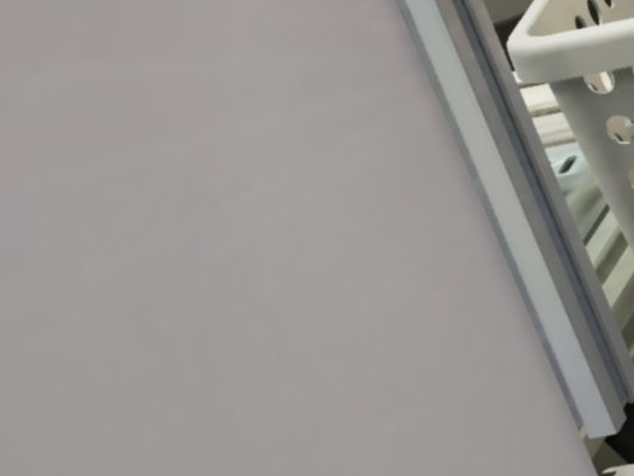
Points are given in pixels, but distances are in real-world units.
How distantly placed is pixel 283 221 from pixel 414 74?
4.03 inches

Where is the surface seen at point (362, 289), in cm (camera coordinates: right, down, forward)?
(1.4, 1.5, 131.6)

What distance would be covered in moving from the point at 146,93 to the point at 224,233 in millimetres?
50

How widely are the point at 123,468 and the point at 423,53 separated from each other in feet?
0.782

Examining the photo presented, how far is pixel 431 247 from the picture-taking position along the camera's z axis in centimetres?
135.7

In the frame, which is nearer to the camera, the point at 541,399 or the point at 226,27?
the point at 226,27

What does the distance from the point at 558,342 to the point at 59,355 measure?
27.3 cm

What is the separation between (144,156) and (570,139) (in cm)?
47.1

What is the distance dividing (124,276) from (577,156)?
18.02 inches

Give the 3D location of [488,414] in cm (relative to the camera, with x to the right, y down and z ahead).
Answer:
(5.3, 5.5, 137.0)

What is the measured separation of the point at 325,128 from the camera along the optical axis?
4.308 feet

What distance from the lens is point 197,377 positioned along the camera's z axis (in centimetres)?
123.0

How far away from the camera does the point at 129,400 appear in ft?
3.932

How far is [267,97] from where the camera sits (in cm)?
128.7

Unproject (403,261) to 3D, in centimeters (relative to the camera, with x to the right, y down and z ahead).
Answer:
(2.6, 0.7, 134.1)

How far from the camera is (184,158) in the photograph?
1243 millimetres

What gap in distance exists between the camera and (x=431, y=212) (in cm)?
136.1

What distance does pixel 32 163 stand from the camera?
117.7 centimetres

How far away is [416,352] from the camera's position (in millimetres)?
1338
